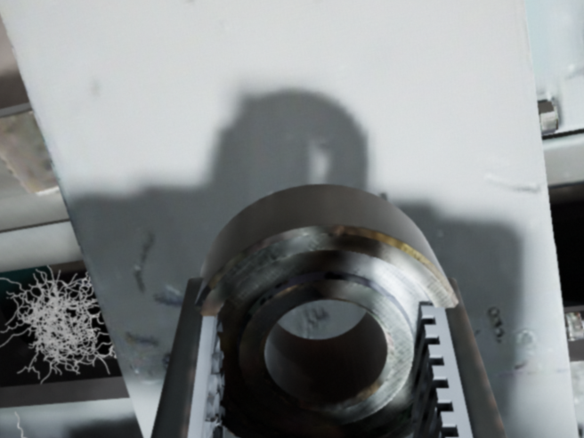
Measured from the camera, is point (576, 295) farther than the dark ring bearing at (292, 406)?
yes
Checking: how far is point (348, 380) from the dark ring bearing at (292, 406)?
The distance is about 1.3 centimeters.
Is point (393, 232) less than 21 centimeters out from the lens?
yes
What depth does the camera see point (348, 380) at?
Roughly 12.2 centimeters.
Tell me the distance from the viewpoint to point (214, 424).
About 10.2 centimeters.
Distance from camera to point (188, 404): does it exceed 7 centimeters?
yes
